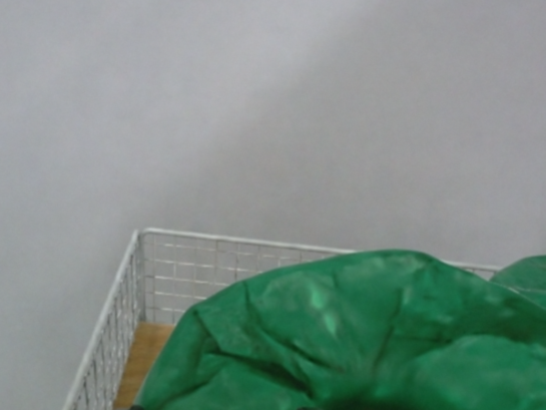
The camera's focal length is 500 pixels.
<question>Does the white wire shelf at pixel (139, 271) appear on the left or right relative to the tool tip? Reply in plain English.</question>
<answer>Horizontally, the white wire shelf is offset from the gripper to the left.</answer>
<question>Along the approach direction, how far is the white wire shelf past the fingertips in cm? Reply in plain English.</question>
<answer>Looking down the gripper's axis, the fingertips are behind the white wire shelf by 19.1 centimeters.</answer>
